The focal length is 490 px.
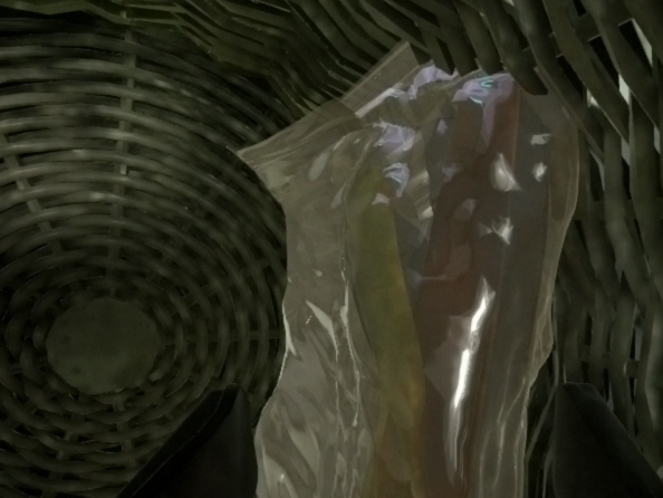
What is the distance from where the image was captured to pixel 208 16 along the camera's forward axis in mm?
130

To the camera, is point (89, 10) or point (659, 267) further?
point (89, 10)

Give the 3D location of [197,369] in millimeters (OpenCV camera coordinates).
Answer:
(-40, 38, 161)

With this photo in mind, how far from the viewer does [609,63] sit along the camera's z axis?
0.219 feet

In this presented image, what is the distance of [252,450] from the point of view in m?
0.092

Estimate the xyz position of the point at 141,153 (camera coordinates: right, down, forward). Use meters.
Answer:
(-0.052, -0.026, 0.154)

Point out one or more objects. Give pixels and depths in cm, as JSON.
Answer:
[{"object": "clear plastic packet", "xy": [392, 277], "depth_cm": 7.5}]

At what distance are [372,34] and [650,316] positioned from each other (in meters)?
0.074

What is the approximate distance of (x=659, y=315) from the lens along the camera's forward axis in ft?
0.233

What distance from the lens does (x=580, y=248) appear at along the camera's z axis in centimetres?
8.2

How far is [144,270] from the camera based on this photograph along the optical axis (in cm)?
15.6

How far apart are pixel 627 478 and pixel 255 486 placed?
6.4 centimetres

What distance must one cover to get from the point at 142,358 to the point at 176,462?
0.306ft

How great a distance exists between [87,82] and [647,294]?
14.7cm

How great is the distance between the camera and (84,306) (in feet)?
0.495

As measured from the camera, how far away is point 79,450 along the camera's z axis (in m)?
0.154
